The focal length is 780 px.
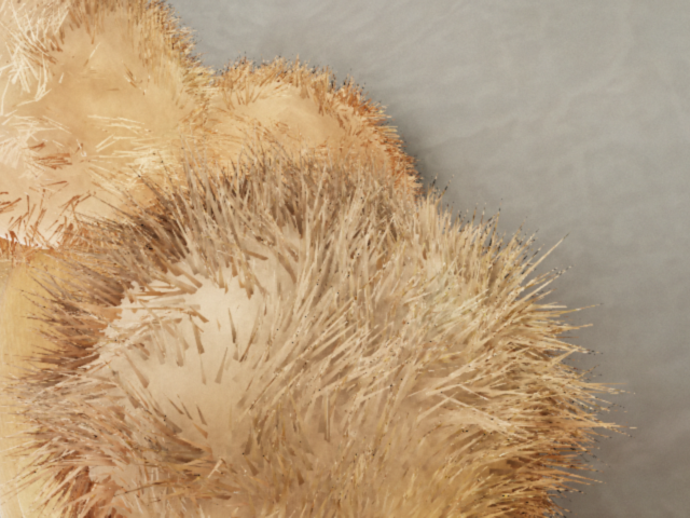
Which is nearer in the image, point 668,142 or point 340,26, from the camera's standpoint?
point 668,142

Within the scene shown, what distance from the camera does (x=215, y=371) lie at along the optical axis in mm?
54

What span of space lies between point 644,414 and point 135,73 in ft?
0.40

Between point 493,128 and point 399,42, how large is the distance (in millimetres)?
40

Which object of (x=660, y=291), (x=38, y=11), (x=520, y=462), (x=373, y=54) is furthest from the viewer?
(x=373, y=54)

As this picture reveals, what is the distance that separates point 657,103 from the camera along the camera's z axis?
165 mm

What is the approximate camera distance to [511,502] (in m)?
0.06

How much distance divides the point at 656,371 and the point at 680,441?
0.047ft

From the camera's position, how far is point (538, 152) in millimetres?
179

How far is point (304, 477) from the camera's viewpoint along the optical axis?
53 mm

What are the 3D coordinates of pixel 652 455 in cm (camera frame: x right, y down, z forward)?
(6.2, 4.0, 15.5)

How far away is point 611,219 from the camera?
6.56 inches

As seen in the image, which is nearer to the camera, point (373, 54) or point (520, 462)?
point (520, 462)

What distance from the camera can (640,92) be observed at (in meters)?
0.17

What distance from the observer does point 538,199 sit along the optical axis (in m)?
0.18

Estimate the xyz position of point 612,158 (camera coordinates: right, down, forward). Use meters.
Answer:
(0.059, -0.022, 0.169)

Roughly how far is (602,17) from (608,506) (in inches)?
4.21
